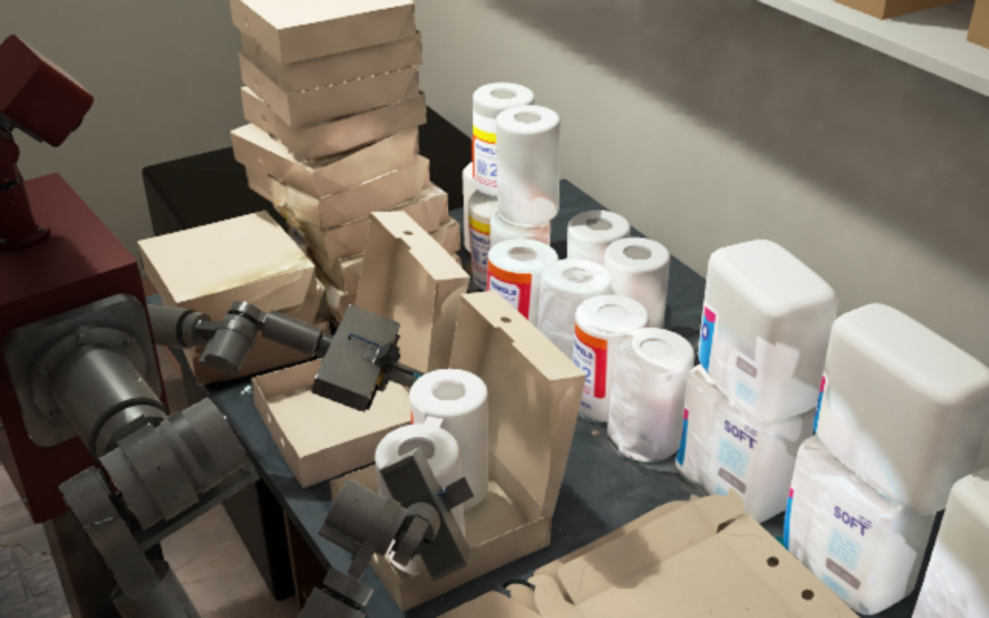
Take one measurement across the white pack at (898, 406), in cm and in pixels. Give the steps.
Physical span ≈ 21.6 cm
Edges: (825, 359), (979, 457)
Apparent span = sqrt((979 - 825)^2 + (457 - 359)^2) = 183 px
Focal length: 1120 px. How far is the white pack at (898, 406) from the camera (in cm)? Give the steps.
Depth = focal length * physical span / apparent span = 1120 * 21.6 / 183 = 132.2 cm
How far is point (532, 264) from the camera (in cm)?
192.8
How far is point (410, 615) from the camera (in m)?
1.531
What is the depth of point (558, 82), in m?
2.547
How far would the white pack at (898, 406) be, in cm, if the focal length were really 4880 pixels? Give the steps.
Depth = focal length * physical span / apparent span = 4880 * 21.6 / 183 = 576.0 cm
